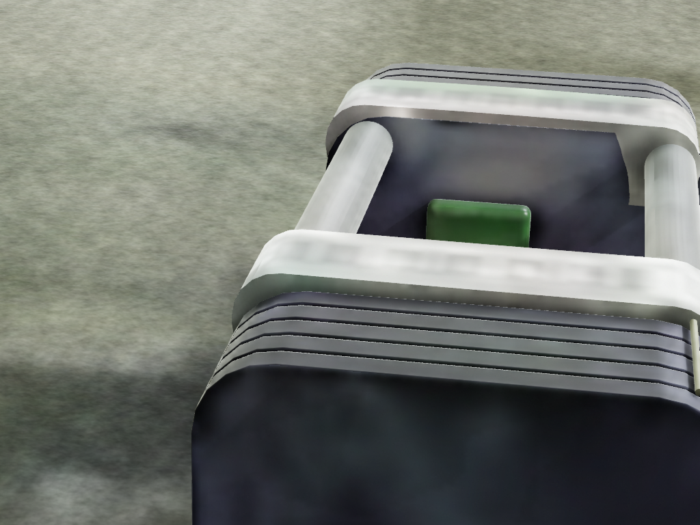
point <258, 415> camera depth (centimeters) ... 46
est. distance point <55, 312> to point <289, 106> (centimeters) ... 39
spatial distance point <566, 500> to point <278, 513> (centimeters) ... 8
point <566, 500> camera depth (centimeters) ... 46
sensor-to-point <278, 513> distance (centimeters) ... 47
measured distance point <258, 415> to point <593, 59> (centimeters) ... 97
point <593, 59> depth estimate (centimeters) ... 139
